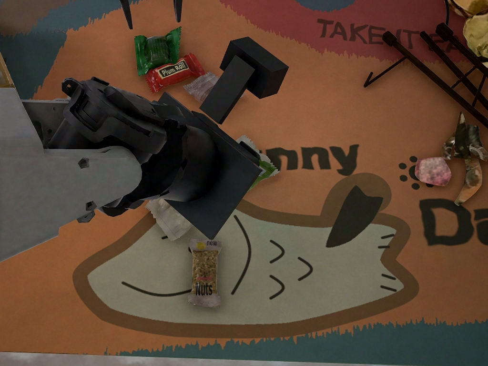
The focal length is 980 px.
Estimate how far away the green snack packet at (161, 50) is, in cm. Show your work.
True size ≈ 5.0 cm
Opposite edges: (135, 56), (180, 46)
Apparent size = √((180 − 135)² + (56 − 46)²) = 46 px
Depth = focal length × true size ÷ apparent size = 980 × 5.0 ÷ 46 = 106.5 cm
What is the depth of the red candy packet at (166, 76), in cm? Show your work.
True size ≈ 6.2 cm
Opposite edges: (148, 84), (199, 62)
Apparent size = √((199 − 148)² + (84 − 62)²) = 56 px
Depth = focal length × true size ÷ apparent size = 980 × 6.2 ÷ 56 = 108.5 cm
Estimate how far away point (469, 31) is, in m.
1.09
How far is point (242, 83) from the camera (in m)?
0.71
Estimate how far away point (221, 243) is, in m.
0.95
